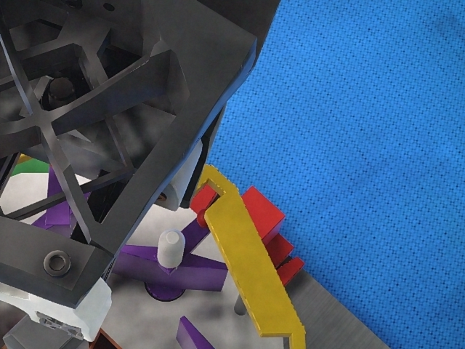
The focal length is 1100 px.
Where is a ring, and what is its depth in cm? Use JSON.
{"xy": [262, 281], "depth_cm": 33.0}
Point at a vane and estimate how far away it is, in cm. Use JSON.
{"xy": [160, 273], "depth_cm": 36.1}
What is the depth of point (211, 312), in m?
0.38
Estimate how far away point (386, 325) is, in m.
0.46
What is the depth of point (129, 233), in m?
0.22
